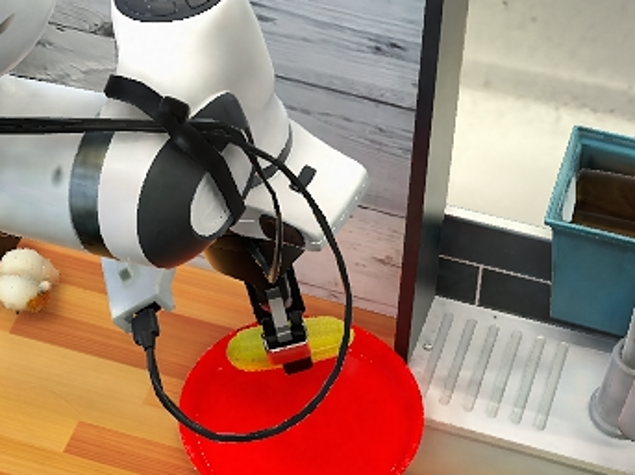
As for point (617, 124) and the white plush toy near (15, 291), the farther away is point (617, 124).
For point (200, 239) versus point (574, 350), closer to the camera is point (200, 239).
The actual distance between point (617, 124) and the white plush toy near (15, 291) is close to 1.2 metres.
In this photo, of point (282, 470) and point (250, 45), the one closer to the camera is point (250, 45).
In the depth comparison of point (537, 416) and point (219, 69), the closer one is point (219, 69).
